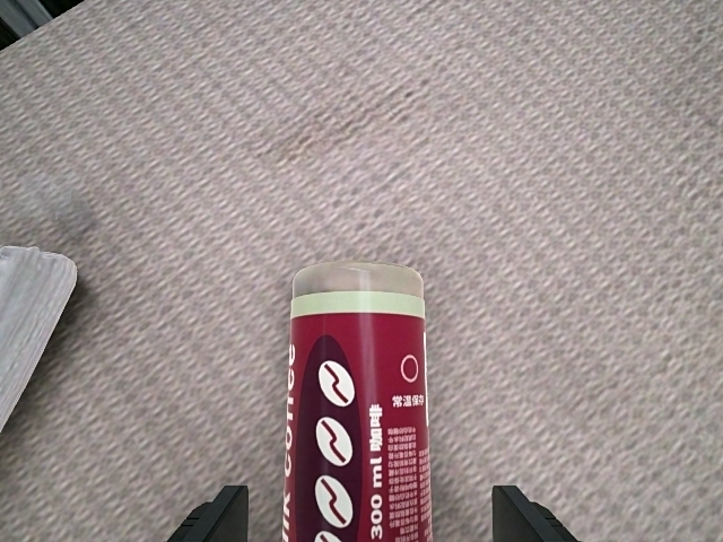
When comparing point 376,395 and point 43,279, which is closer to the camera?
point 376,395

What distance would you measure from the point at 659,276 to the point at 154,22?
0.29m

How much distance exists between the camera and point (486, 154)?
22.3 cm

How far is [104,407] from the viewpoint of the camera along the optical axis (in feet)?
0.64

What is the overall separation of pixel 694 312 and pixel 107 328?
0.27m

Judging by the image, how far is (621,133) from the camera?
22.5 cm

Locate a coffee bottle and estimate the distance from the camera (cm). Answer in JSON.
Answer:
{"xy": [364, 350], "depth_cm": 14.8}

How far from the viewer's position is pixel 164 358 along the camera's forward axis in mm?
200

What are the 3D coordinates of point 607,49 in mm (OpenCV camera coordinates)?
(133, -120, 237)

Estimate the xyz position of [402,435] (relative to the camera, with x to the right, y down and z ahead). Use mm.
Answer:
(14, 55, 146)

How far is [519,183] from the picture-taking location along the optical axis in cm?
21.9

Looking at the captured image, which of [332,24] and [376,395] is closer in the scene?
[376,395]

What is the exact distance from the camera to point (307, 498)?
0.14m

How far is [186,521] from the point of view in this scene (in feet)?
0.41

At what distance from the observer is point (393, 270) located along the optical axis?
15.8 centimetres

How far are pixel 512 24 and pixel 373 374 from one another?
20.9 cm

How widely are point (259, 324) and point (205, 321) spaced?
0.083 feet

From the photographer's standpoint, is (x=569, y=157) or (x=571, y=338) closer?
(x=571, y=338)
